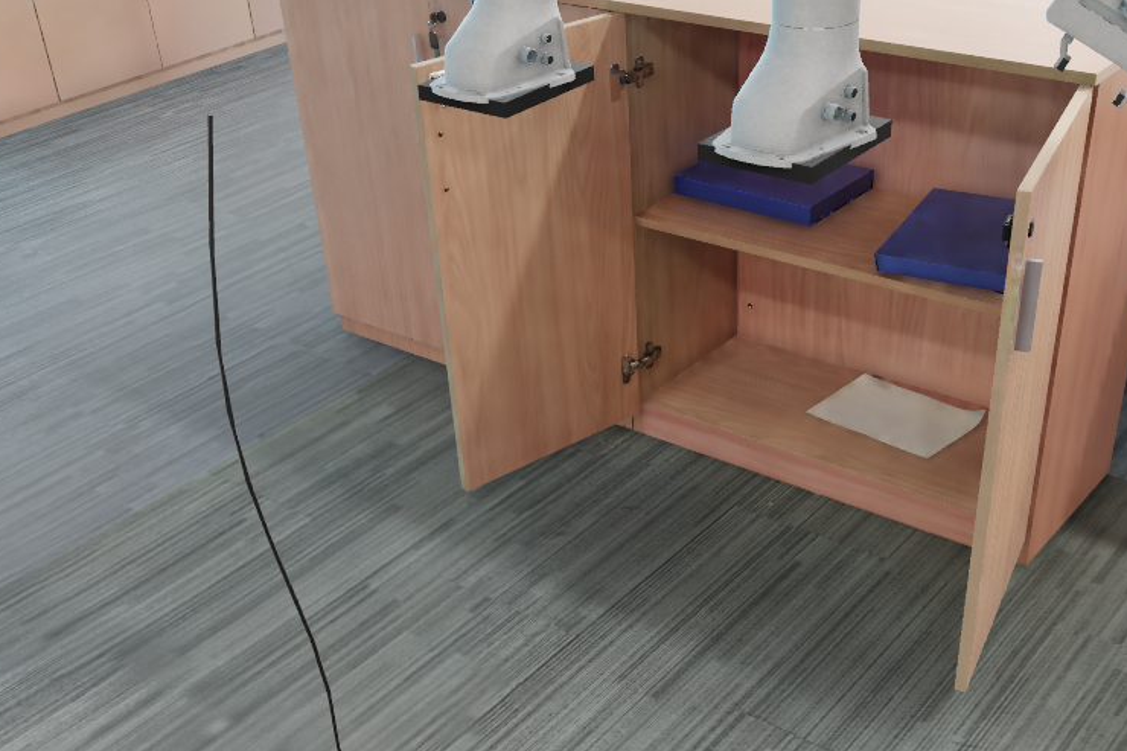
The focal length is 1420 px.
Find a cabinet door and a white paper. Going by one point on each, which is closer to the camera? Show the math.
Cabinet door: at (1040, 253), depth ≈ 194.5 cm
White paper: at (925, 419), depth ≈ 286.8 cm
Comparison: 194.5 < 286.8
Answer: cabinet door
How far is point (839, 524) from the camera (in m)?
2.710
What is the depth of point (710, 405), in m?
2.958
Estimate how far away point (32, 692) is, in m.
2.411
